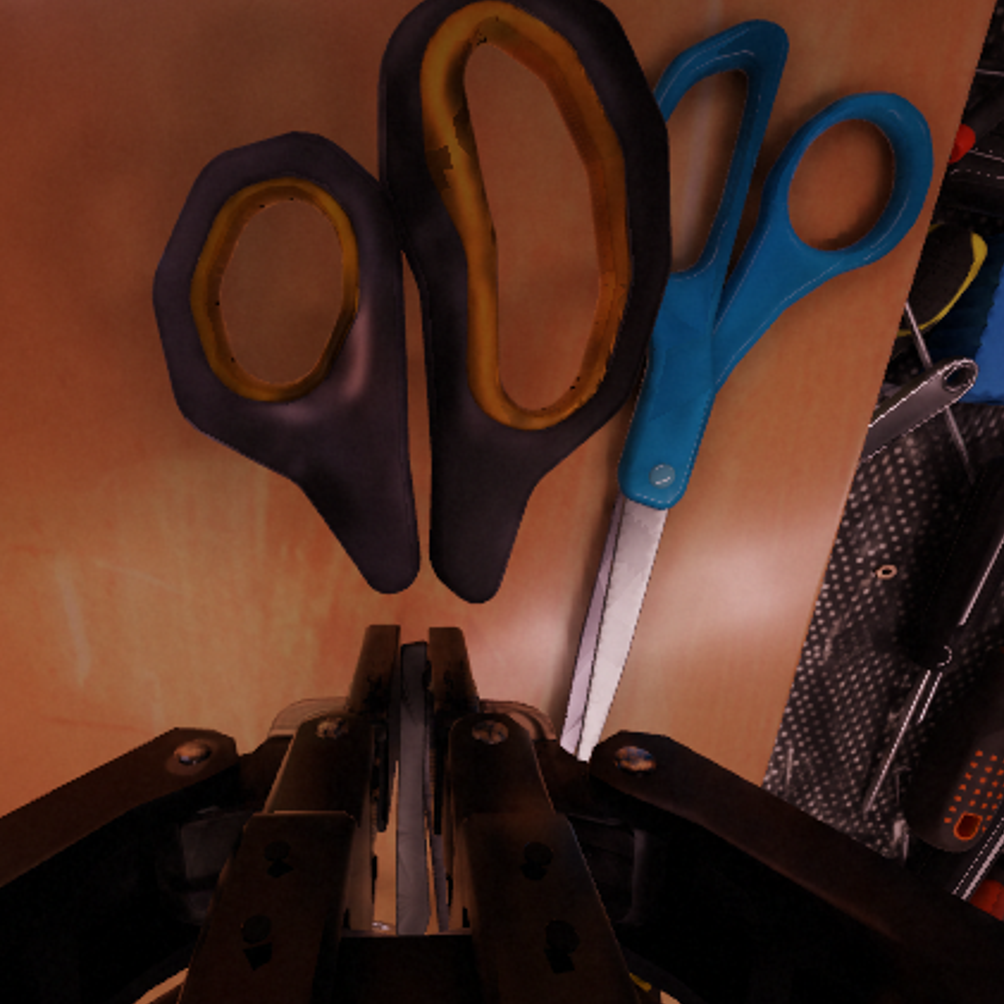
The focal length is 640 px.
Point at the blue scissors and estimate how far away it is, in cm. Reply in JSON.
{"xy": [683, 342], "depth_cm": 15.7}
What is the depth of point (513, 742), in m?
0.089
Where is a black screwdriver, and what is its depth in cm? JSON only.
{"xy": [983, 516], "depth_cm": 27.6}
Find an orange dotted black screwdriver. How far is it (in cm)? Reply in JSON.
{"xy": [969, 730], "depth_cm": 31.0}
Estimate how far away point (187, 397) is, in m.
0.109
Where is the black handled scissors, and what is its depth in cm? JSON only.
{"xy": [578, 60], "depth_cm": 9.3}
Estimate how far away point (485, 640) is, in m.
0.188
